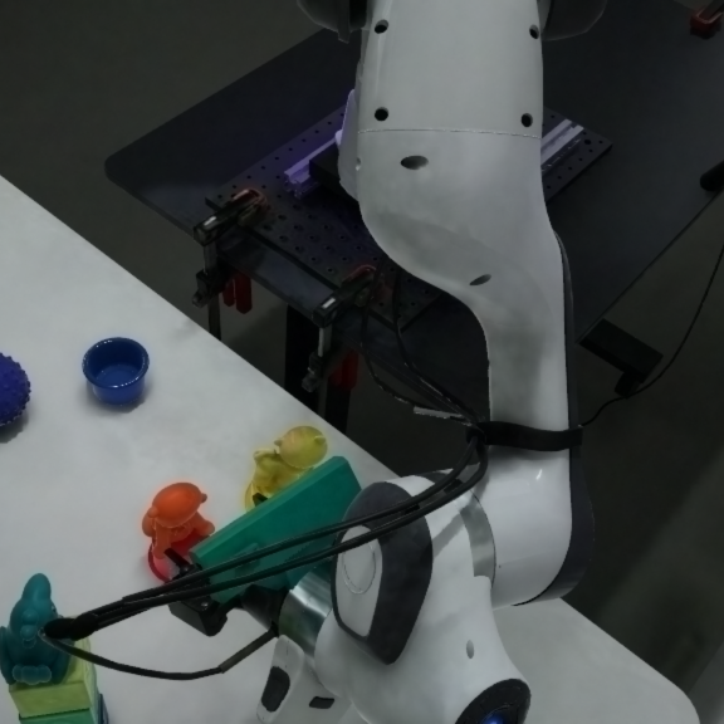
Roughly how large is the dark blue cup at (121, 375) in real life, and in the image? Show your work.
True size: about 7.9 cm
Opposite edges: (103, 339), (134, 400)
Apparent size = sqrt((134 - 103)^2 + (400 - 339)^2) = 68 px
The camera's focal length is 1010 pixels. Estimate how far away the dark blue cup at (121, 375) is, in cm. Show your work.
Depth = focal length * true size / apparent size = 1010 * 7.9 / 68 = 117.3 cm
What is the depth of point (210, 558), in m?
0.680
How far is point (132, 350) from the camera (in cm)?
117.8
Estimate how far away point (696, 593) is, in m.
1.748
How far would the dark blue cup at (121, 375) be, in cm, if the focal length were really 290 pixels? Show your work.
Depth = focal length * true size / apparent size = 290 * 7.9 / 68 = 33.7 cm
